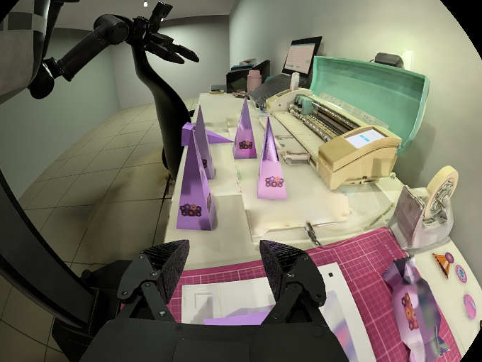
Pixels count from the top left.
The gripper's remaining advance to be level with the paper pyramid at (272, 172) is 16.2 cm.
Moving straight along its axis, the tool tip reaches the level of the clear tape dispenser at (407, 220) after 4.3 cm.
The left/right displacement of the clear tape dispenser relative to the tool tip is 29.9 cm to the right.
The off-center distance of the paper pyramid at (272, 172) from the gripper centerline is 7.9 cm to the right.
Lining my fingers up with the spot at (358, 282) takes a sideways move of 18.3 cm to the right.
Between the spot at (183, 194) and the spot at (398, 143), the end-of-arm tool is nearest to the spot at (183, 194).
According to the wrist camera, the paper pyramid at (272, 172) sits relative to the claw's center line at 5.3 cm up.
